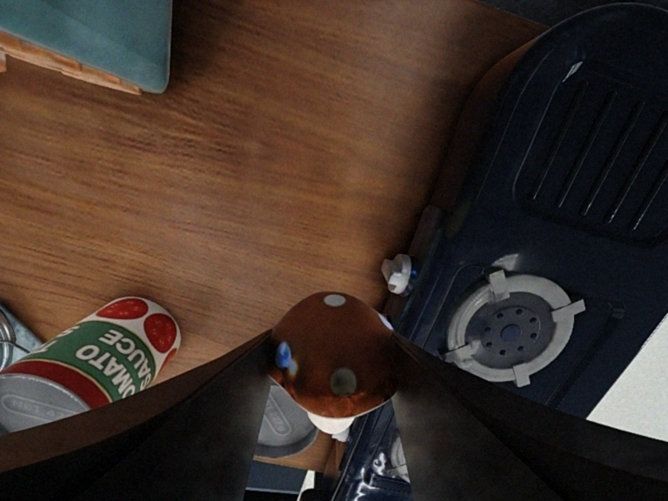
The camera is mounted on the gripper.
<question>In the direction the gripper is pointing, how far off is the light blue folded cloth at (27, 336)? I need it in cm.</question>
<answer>6.3 cm along the approach axis.</answer>
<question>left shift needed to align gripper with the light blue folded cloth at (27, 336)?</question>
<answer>yes</answer>
